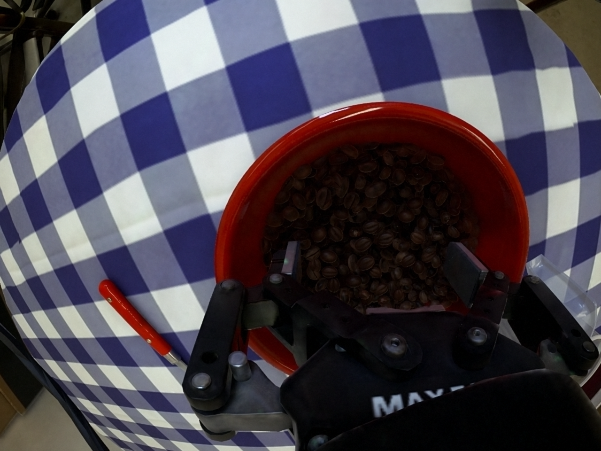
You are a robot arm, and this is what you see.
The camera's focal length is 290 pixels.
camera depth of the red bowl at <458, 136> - 10.2 cm.
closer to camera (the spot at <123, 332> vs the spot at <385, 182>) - The spot at <385, 182>.
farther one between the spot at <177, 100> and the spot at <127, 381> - The spot at <127, 381>.
